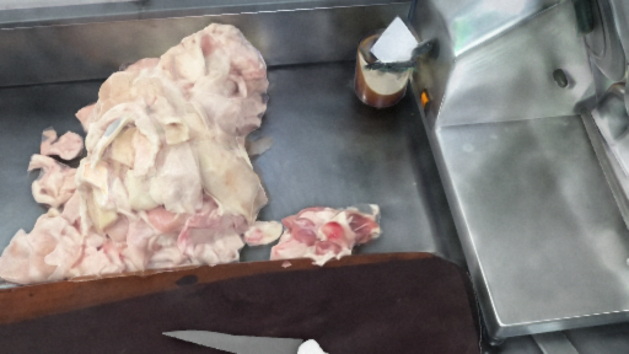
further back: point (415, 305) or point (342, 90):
Point (342, 90)
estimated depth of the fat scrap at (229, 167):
0.656m
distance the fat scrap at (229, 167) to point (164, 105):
0.107m
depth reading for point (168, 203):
0.620m
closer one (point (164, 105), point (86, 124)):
Point (164, 105)
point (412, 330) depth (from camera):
0.604m
